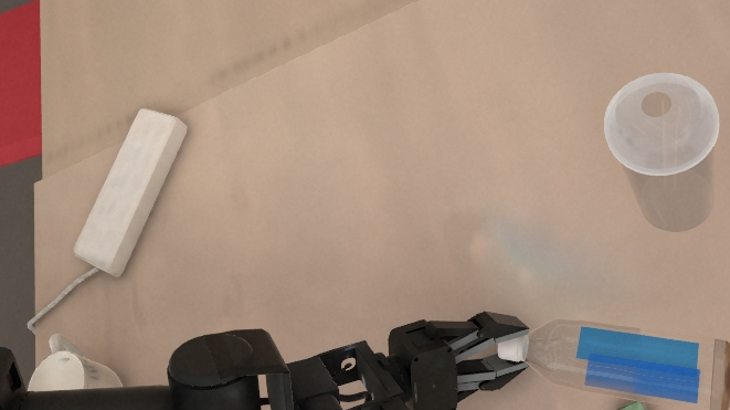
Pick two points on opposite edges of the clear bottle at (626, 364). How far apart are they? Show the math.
Physical span: about 6.9 cm
Opposite edges: (622, 398), (631, 327)
Span in pixels = sqrt((631 - 622)^2 + (398 - 327)^2) = 72 px
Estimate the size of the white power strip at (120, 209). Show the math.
Physical span: about 23.6 cm
Opposite edges: (95, 266), (164, 113)
Span in pixels = sqrt((164 - 95)^2 + (266 - 113)^2) = 168 px
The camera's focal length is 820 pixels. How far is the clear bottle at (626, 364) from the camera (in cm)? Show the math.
Depth = focal length * physical span / span in pixels = 820 * 6.9 / 72 = 78.6 cm
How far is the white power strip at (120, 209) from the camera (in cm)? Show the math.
Depth = focal length * physical span / span in pixels = 820 * 23.6 / 168 = 115.2 cm
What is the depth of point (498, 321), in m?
0.806
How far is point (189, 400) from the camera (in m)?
0.701
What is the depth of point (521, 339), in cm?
81.4
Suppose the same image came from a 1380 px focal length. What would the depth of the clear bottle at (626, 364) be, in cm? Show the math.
Depth = focal length * physical span / span in pixels = 1380 * 6.9 / 72 = 132.2 cm
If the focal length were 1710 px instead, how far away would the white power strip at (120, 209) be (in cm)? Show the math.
Depth = focal length * physical span / span in pixels = 1710 * 23.6 / 168 = 240.2 cm
